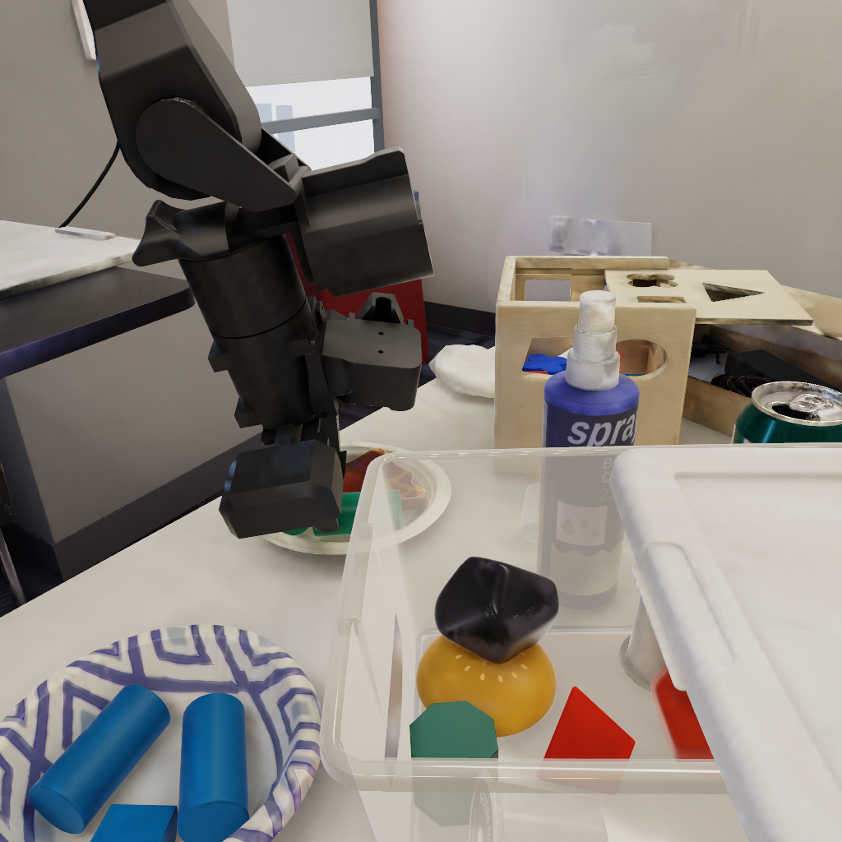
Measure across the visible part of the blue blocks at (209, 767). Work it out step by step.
True span: about 2.9 cm
Edges: (180, 767), (247, 767)
Apparent span = 247 - 180 = 67 px
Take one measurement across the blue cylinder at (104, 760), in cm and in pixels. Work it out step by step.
True span: about 2.9 cm
Edges: (78, 736), (125, 779)
Apparent span = sqrt((125 - 78)^2 + (779 - 736)^2) = 64 px
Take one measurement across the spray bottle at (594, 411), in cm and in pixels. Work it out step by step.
True span: about 5.0 cm
Edges: (542, 409), (637, 413)
Apparent span = sqrt((637 - 542)^2 + (413 - 409)^2) = 95 px
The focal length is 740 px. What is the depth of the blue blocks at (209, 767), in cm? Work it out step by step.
Depth = focal length * true span / apparent span = 740 * 2.9 / 67 = 32.0 cm
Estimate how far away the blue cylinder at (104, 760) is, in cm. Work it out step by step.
Depth = focal length * true span / apparent span = 740 * 2.9 / 64 = 33.5 cm
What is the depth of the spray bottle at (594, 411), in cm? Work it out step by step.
Depth = focal length * true span / apparent span = 740 * 5.0 / 95 = 38.9 cm
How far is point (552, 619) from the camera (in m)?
0.378
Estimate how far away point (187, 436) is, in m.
1.874
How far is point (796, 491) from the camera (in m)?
0.323
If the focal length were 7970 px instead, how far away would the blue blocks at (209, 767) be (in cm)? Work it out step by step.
Depth = focal length * true span / apparent span = 7970 * 2.9 / 67 = 345.0 cm
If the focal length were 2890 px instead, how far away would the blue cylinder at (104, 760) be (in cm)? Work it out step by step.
Depth = focal length * true span / apparent span = 2890 * 2.9 / 64 = 131.0 cm
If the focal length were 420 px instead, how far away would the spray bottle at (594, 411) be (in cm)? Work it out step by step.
Depth = focal length * true span / apparent span = 420 * 5.0 / 95 = 22.1 cm
